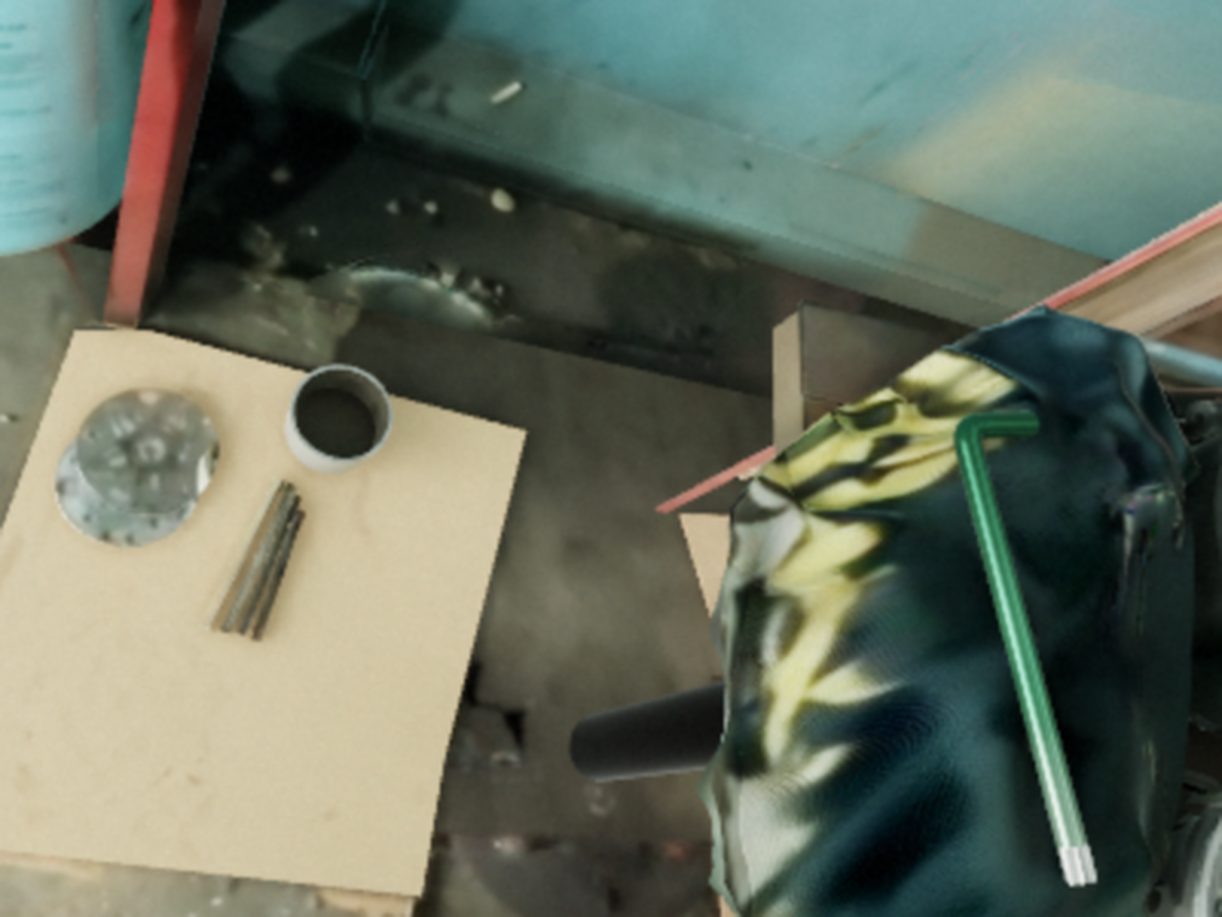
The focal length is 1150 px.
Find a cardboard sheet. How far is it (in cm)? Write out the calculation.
Location: (365, 686)
Edge pixels: (156, 867), (270, 364)
Size in the image = sqrt((270 - 156)^2 + (867 - 364)^2) = 516 px
True size ≈ 36.6 cm
Distance = focal length * true size / size in the image = 1150 * 36.6 / 516 = 81.6 cm
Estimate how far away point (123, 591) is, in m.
0.81
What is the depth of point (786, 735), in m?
0.35
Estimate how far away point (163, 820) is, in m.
0.77
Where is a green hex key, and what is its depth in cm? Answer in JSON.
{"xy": [1018, 649], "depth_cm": 32.7}
